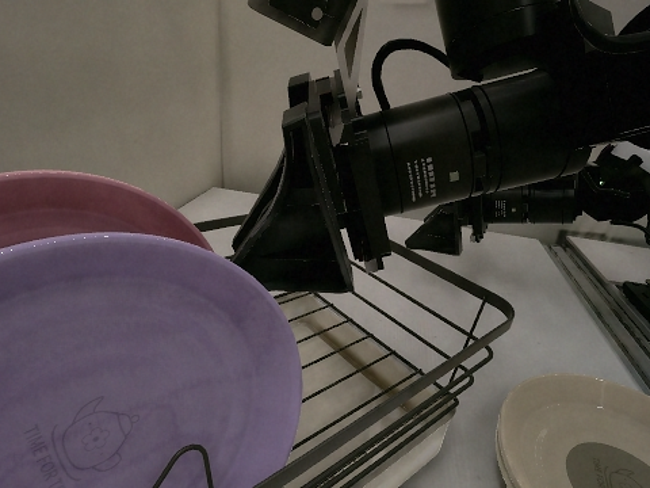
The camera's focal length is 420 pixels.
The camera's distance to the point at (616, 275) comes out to 712 millimeters.
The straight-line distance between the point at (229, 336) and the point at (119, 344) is 52 millimeters.
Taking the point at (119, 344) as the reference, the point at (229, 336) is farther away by 30 millimeters.
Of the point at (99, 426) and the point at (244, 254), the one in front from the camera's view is the point at (99, 426).
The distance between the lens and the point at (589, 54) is 160 millimeters.
